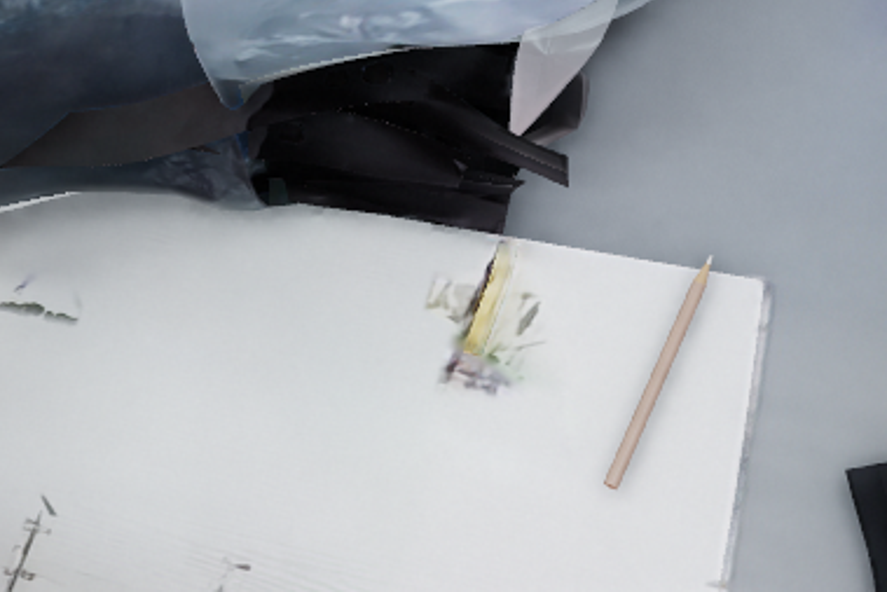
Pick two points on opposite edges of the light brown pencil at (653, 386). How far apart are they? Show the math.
Real span ≈ 13.6 cm
Edge pixels: (609, 488), (711, 257)
Span in the image = √((711 − 609)² + (488 − 257)²) = 253 px
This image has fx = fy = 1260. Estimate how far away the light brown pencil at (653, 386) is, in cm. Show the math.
Distance from the camera = focal length × real span ÷ span in the image = 1260 × 13.6 ÷ 253 = 67.7 cm
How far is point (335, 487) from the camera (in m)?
0.658
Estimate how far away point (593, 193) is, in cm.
71.3
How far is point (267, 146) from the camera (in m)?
0.702
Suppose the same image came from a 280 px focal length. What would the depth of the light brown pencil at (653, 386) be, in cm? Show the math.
Distance from the camera = focal length × real span ÷ span in the image = 280 × 13.6 ÷ 253 = 15.1 cm
